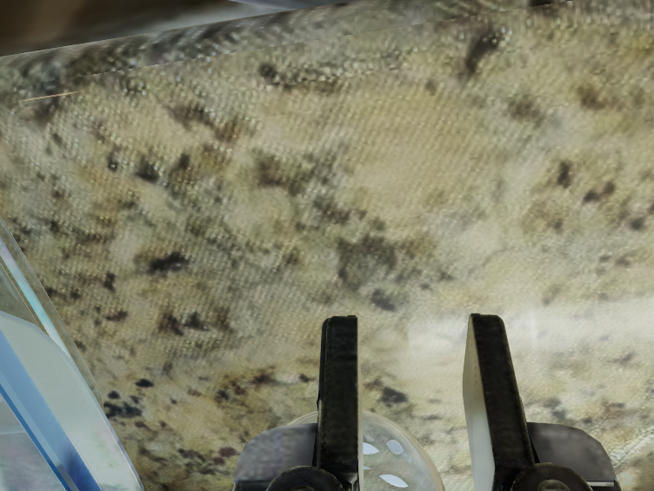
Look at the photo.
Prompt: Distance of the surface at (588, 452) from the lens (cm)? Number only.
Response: 11.1

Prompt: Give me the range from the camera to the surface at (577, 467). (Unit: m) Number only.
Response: 0.109

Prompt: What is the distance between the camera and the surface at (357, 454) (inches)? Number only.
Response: 4.4

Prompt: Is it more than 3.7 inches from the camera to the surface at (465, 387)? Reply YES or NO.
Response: YES

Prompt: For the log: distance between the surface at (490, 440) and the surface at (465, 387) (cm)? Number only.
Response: 3.1

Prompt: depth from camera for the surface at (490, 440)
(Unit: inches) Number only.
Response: 4.4

